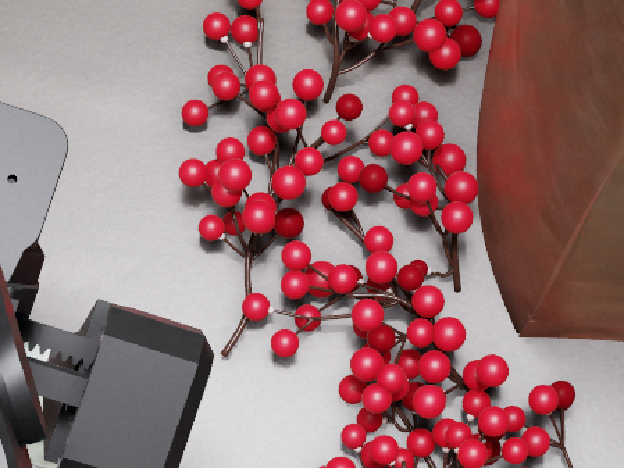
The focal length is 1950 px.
sensor-to-spot at (501, 347) distance: 0.918 metres
sensor-to-spot at (191, 102) distance: 0.937 metres
sensor-to-spot at (232, 363) distance: 0.915 metres
